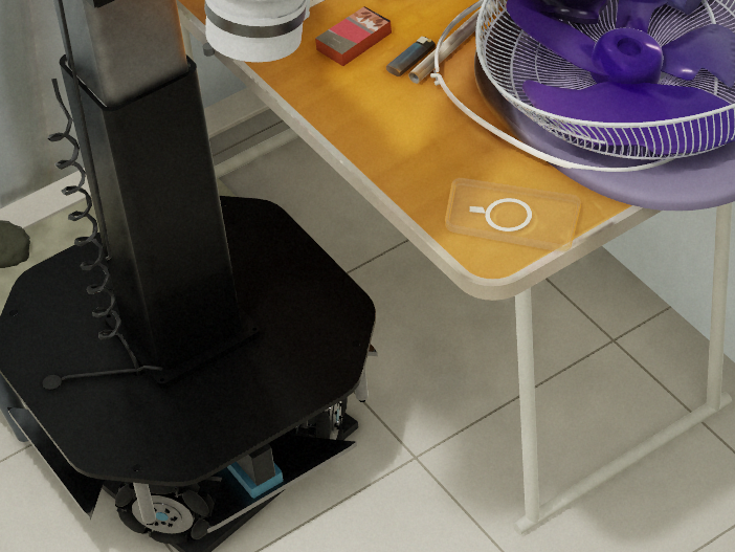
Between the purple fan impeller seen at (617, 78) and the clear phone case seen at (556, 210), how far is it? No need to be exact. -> The distance separating the clear phone case seen at (556, 210) and the purple fan impeller seen at (617, 78) is roughly 0.2 m.
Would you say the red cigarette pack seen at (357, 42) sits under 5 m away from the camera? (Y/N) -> Y
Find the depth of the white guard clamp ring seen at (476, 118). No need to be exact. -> The estimated depth of the white guard clamp ring seen at (476, 118) from the camera is 2.6 m.
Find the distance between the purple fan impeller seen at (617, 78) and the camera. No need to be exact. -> The camera is separated from the purple fan impeller seen at (617, 78) by 2.5 m.
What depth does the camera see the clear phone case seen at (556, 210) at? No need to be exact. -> In camera coordinates, the clear phone case seen at (556, 210) has a depth of 2.5 m.
